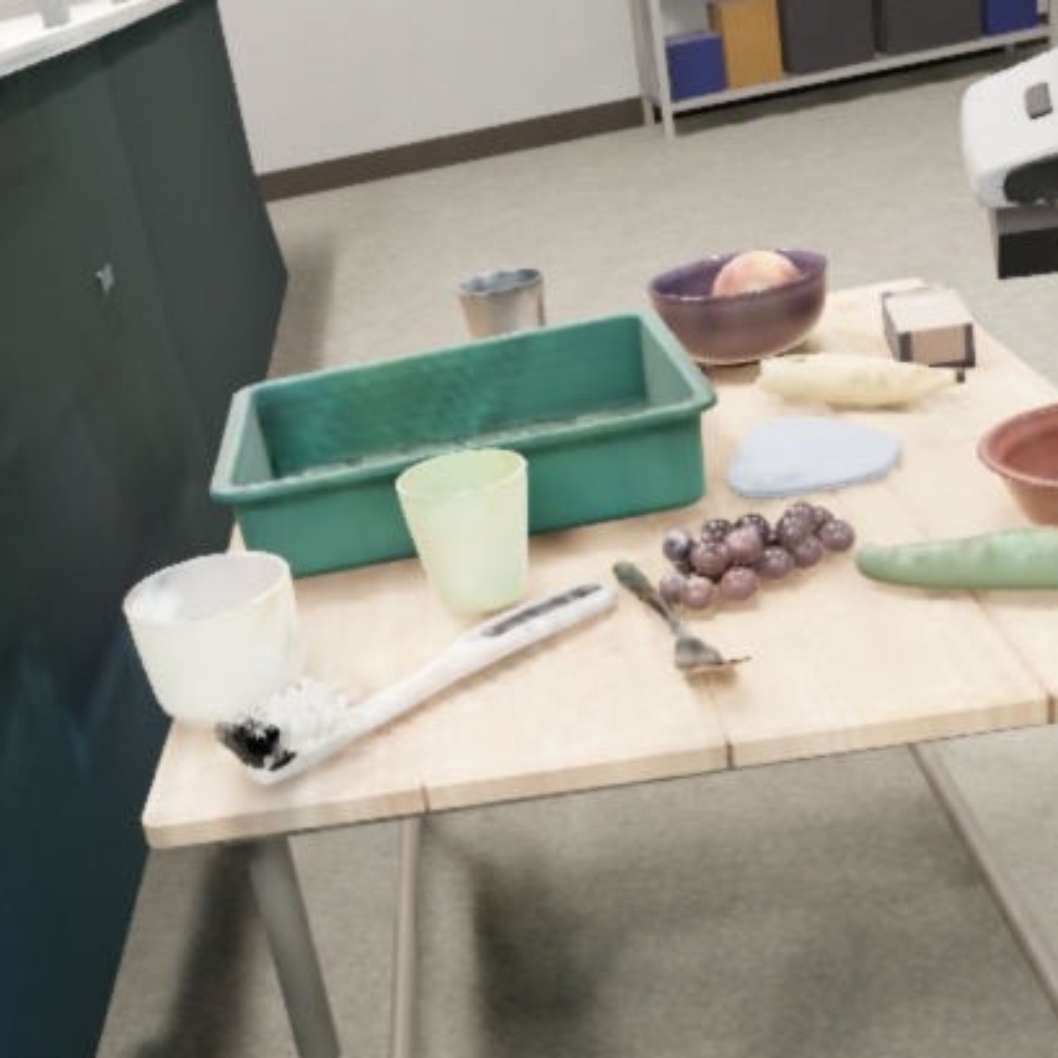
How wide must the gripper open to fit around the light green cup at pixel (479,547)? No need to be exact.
7 cm
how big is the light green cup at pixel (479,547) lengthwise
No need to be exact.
10 cm
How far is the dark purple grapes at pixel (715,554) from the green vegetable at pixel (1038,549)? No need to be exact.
17 cm
